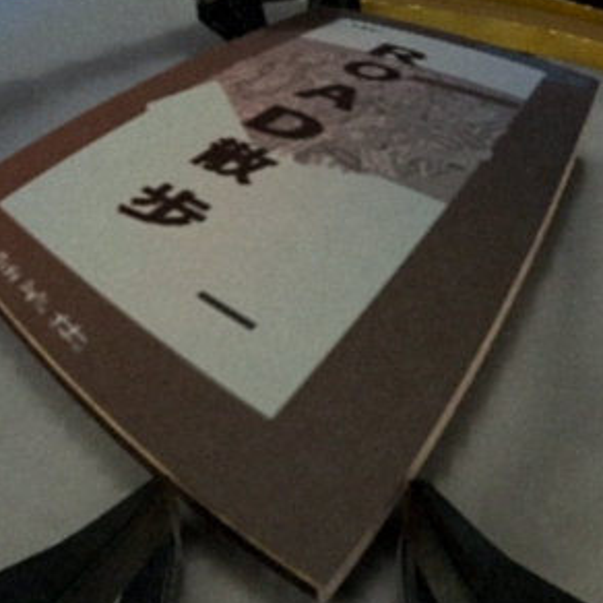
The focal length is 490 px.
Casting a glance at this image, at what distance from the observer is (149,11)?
0.37 m

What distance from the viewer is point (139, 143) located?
13.8 centimetres

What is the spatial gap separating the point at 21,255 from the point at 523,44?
1.097 ft

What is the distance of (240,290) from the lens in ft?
0.32

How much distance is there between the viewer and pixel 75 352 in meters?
0.09

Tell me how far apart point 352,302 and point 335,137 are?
0.06m

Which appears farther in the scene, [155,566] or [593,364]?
[593,364]

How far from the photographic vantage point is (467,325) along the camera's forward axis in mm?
91

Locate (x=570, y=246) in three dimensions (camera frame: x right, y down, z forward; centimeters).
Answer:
(9.8, -1.8, 15.8)

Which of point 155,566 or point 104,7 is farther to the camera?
point 104,7

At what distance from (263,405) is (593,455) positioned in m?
0.09

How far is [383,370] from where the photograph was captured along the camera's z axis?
0.09 metres

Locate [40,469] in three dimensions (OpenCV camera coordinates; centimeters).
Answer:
(-6.6, 4.4, 10.9)

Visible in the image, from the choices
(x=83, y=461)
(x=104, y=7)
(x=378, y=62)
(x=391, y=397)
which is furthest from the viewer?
(x=104, y=7)

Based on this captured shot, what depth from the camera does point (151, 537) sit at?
7.9 centimetres

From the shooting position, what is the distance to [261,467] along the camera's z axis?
7.4 cm

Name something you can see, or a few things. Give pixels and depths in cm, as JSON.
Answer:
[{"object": "brown covered book", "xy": [281, 329], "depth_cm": 9.2}]

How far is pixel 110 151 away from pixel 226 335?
81 mm
